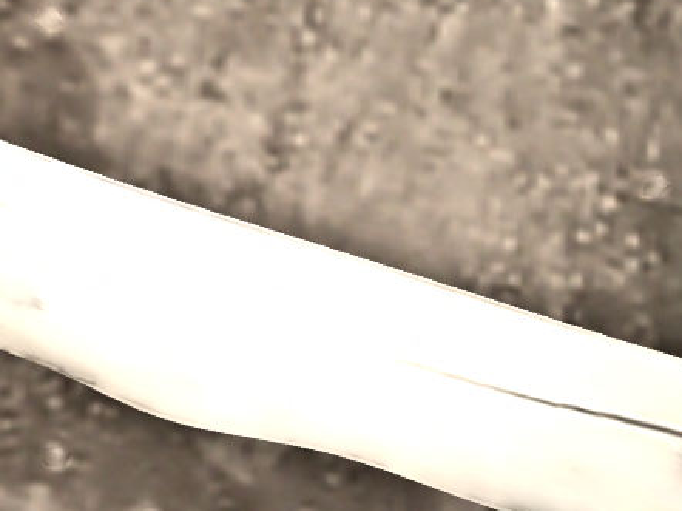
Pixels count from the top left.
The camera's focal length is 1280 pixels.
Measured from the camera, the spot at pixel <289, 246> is 353 millimeters away.
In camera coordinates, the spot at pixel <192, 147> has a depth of 380 millimeters.
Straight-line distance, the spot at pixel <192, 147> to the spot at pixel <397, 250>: 68 millimeters.
